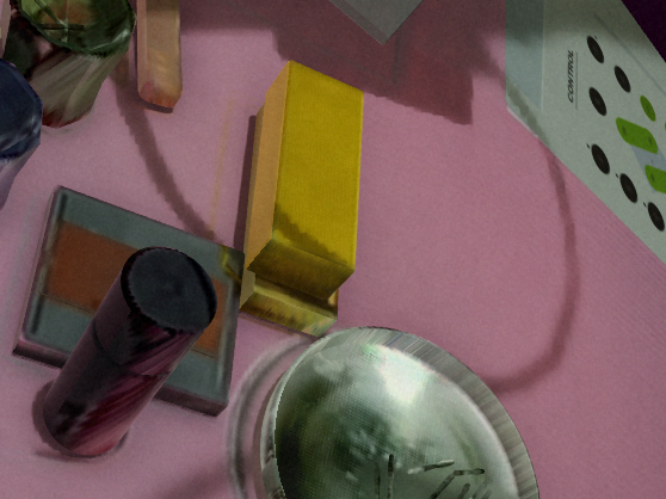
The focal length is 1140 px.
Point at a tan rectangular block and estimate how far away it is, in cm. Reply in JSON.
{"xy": [160, 76], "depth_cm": 29.4}
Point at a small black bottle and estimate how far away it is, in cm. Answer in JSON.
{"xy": [84, 411], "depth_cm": 22.6}
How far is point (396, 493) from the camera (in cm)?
26.8
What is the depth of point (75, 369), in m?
0.222
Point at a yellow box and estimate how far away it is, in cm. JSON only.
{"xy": [319, 151], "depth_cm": 28.1}
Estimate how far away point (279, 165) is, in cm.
27.4
